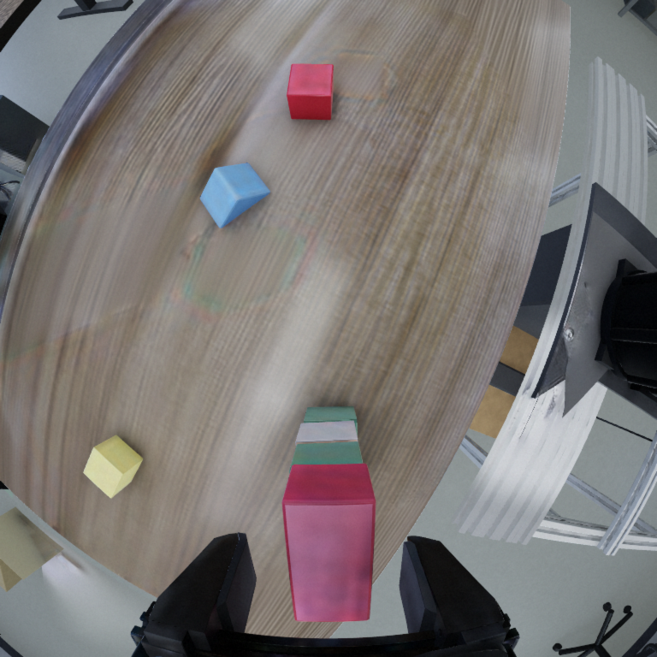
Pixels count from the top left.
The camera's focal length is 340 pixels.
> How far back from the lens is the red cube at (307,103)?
Roughly 18.5 cm.
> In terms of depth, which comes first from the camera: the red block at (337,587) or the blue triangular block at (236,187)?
the red block
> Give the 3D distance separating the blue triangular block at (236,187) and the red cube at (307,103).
About 7.4 cm.
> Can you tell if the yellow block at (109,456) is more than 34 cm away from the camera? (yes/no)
no
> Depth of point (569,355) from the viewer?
Estimated at 19.8 cm.
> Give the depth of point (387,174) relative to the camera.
Depth: 20.7 cm.
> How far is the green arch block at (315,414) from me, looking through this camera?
The camera is 19.3 cm from the green arch block at (315,414).
